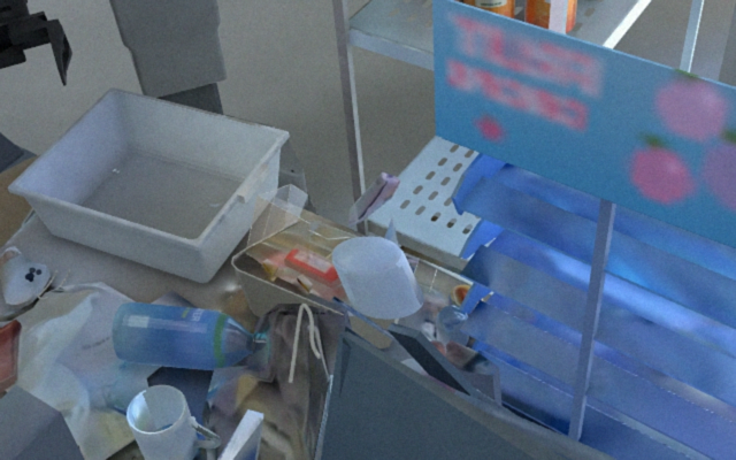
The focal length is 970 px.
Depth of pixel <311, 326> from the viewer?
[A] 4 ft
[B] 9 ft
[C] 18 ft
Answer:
A
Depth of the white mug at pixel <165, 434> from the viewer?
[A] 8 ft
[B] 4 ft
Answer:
B
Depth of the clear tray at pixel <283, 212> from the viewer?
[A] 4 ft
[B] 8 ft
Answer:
A
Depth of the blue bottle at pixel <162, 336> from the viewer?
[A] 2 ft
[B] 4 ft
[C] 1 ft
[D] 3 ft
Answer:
B
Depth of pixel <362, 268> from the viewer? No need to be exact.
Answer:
4 ft
